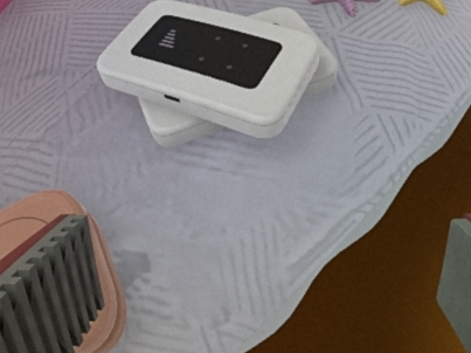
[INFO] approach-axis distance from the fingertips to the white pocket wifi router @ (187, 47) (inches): 4.8
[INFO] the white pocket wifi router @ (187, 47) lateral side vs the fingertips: left
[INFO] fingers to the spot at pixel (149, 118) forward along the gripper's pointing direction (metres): 0.111
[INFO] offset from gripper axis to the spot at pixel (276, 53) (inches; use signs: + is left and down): [-0.1, -1.6]
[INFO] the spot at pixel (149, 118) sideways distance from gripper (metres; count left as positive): 0.054
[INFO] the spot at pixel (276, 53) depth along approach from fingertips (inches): 4.6
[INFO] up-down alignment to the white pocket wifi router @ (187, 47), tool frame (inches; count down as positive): -1.7
